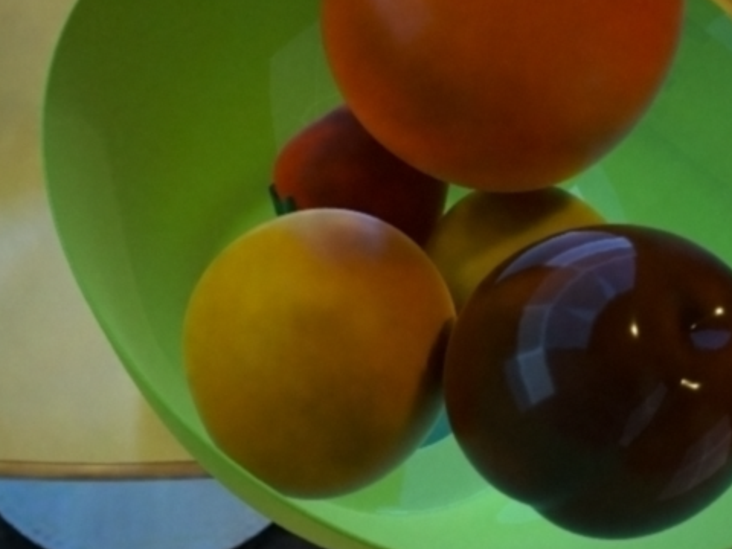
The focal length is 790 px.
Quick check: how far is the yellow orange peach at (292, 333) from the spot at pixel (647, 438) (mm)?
Looks like 60 mm.
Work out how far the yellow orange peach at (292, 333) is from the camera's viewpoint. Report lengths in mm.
Approximately 138 mm.
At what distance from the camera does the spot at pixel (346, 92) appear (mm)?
It's roughly 156 mm from the lens.
